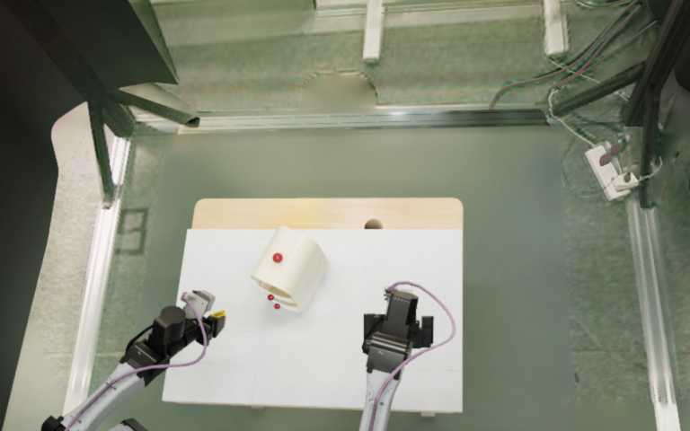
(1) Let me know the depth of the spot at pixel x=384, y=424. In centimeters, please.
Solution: Roughly 133cm from the viewpoint.
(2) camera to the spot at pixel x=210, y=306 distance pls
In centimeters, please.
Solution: It's roughly 169cm from the lens.
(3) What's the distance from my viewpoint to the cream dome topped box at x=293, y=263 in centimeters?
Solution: It's roughly 179cm from the lens.
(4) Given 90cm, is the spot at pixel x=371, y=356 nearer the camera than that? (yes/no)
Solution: no
